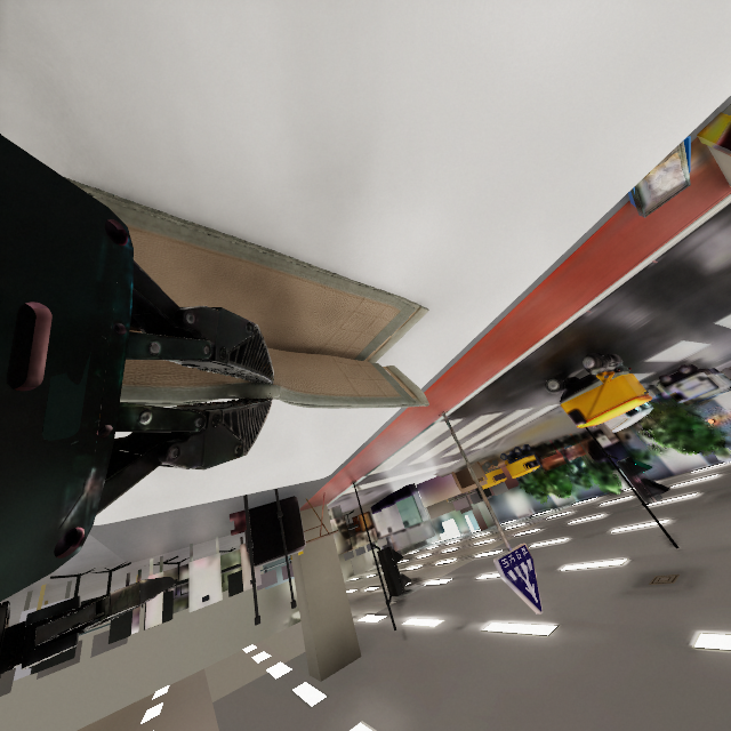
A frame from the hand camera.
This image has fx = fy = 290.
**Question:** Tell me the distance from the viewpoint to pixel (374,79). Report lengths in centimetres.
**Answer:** 16.7 cm.

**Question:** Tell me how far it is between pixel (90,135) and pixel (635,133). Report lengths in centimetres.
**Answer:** 39.9 cm.

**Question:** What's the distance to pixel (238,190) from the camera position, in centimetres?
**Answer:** 19.3 cm.

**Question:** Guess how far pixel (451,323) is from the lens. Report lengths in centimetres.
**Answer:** 41.1 cm.

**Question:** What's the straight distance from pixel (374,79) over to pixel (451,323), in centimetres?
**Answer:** 29.1 cm.

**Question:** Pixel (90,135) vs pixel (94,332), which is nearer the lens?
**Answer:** Pixel (94,332).

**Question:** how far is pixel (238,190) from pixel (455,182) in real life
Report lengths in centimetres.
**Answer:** 16.8 cm.

